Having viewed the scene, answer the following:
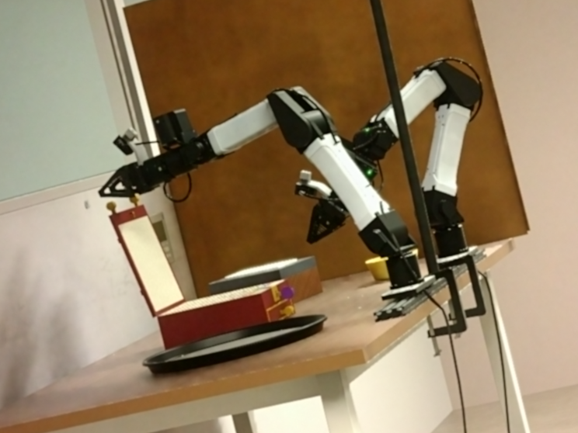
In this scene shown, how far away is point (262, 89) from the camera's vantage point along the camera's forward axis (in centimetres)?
557.4

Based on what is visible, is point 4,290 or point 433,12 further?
point 433,12

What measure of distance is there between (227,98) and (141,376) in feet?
4.54

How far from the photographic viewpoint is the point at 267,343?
4.23 meters

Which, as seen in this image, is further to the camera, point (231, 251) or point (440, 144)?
point (231, 251)

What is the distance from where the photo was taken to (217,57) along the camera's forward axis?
5.60 metres

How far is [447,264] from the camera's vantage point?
480.4cm

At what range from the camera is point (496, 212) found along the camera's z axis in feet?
17.87

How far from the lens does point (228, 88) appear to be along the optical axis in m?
5.60

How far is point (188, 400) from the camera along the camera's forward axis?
397.8cm

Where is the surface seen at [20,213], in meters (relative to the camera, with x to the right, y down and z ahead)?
(-0.551, -0.006, 4.727)

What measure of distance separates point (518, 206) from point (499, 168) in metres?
0.10

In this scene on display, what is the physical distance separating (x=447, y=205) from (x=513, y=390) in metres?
0.73

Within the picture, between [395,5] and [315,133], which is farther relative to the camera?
[395,5]

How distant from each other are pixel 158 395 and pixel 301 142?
71.3 cm

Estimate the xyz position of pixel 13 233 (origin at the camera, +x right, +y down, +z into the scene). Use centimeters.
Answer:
(-55.8, 3.4, 466.8)

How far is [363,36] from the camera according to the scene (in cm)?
548.1
